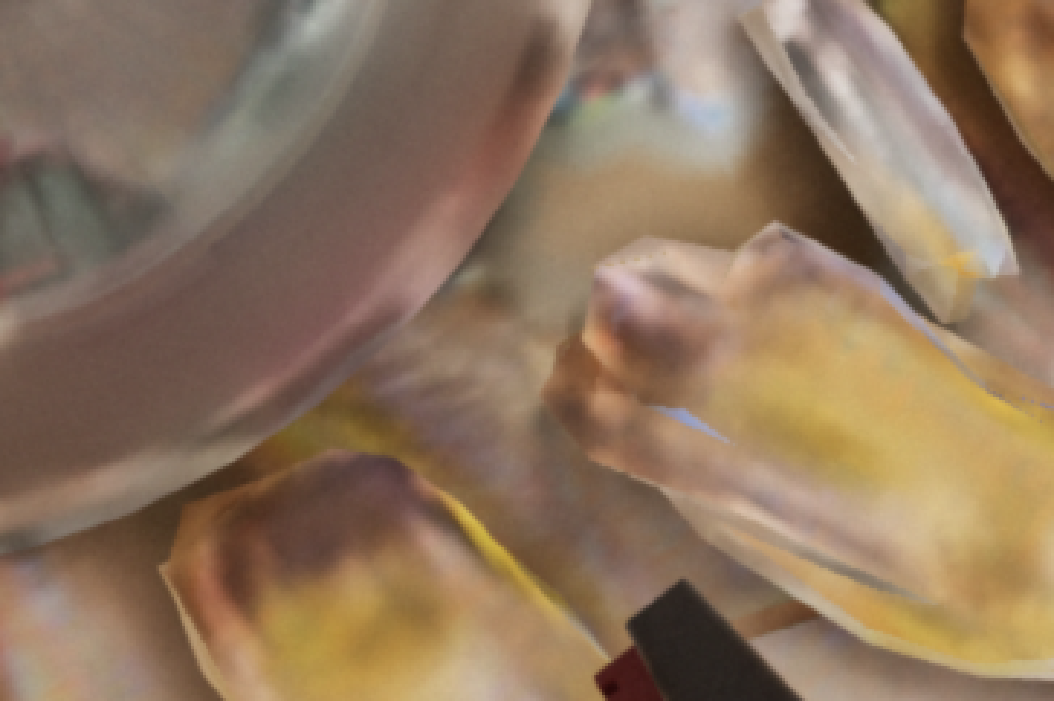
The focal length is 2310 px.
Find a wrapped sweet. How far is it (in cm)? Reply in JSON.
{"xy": [925, 427], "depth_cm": 22.7}
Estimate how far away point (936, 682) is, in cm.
23.2
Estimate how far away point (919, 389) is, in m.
0.23
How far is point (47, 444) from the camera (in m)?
0.23
